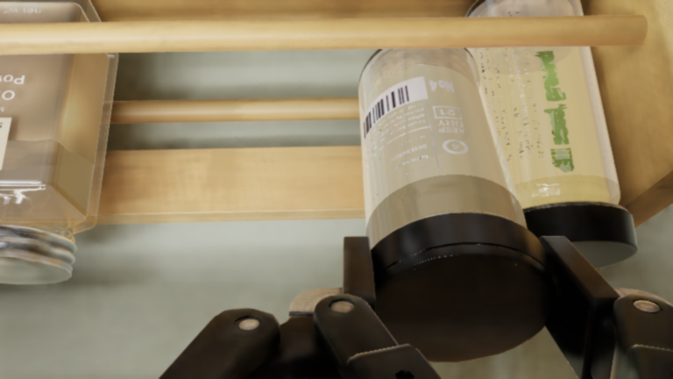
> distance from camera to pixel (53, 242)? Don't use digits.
Two hundred three millimetres
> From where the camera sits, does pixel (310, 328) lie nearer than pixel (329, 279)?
Yes
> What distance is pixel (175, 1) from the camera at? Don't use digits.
Two hundred thirty-four millimetres
